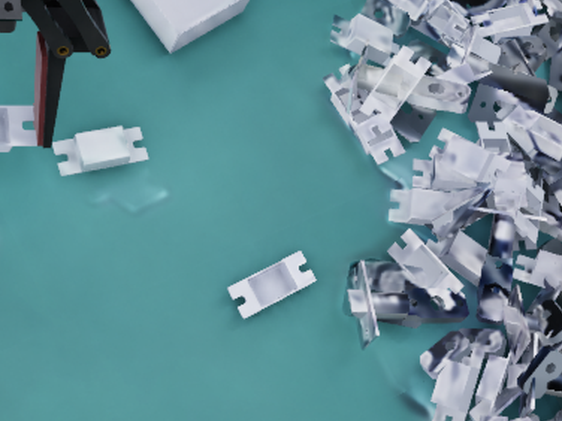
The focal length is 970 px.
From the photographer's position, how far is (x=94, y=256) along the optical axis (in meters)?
0.677

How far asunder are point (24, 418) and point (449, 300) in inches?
12.23

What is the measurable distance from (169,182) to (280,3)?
0.571 feet

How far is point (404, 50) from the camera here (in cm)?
71.2

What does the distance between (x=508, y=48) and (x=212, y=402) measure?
0.366 m

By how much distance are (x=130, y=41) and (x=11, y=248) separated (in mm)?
176

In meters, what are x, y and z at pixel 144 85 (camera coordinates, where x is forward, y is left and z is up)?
(0.719, 0.098, 0.090)

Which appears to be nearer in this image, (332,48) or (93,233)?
(93,233)

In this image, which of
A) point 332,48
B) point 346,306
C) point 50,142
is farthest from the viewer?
point 332,48

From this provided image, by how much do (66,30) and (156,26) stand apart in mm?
198

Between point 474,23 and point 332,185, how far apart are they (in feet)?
0.639

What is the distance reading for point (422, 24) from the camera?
2.575 ft

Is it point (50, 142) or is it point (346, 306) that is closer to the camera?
point (50, 142)

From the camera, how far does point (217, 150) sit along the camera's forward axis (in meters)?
0.723

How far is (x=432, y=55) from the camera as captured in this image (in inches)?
30.42

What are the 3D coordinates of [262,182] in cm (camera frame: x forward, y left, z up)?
(72.6, 1.3, 2.0)

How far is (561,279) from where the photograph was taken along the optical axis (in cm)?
72.3

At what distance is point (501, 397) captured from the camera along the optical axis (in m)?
0.709

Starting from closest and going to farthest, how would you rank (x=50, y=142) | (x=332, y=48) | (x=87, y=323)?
(x=50, y=142)
(x=87, y=323)
(x=332, y=48)

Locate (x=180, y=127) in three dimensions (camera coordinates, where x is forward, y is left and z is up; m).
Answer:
(0.719, 0.073, 0.060)

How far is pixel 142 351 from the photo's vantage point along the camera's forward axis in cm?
66.9

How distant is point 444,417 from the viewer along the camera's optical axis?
0.710 meters
